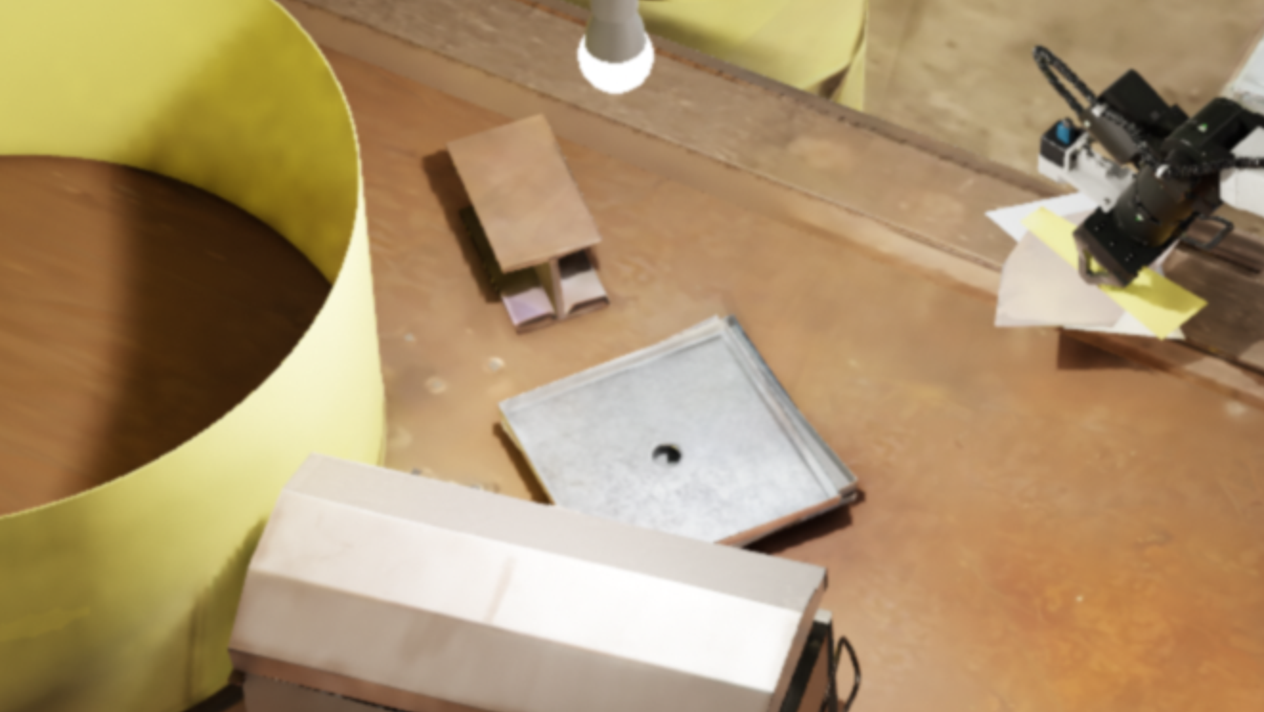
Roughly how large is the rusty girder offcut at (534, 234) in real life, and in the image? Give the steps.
Real size ≈ 19.5 cm
Edges: (486, 130), (573, 317)
Size in pixels = sqrt((573 - 486)^2 + (317 - 130)^2) = 206 px
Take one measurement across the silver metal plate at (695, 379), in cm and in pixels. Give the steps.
Real size ≈ 23.4 cm
Edges: (548, 498), (785, 409)
Size in pixels = sqrt((785 - 548)^2 + (498 - 409)^2) = 253 px
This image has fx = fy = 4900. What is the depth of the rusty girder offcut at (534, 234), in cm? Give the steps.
Depth = focal length * real size / size in pixels = 4900 * 19.5 / 206 = 463.8 cm
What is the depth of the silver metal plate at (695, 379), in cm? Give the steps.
Depth = focal length * real size / size in pixels = 4900 * 23.4 / 253 = 453.2 cm
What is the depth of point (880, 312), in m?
4.57
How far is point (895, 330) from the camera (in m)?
4.55
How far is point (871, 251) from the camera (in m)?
4.61
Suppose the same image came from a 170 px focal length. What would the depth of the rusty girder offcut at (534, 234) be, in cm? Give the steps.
Depth = focal length * real size / size in pixels = 170 * 19.5 / 206 = 16.1 cm
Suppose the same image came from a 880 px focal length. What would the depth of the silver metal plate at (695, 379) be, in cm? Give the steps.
Depth = focal length * real size / size in pixels = 880 * 23.4 / 253 = 81.4 cm
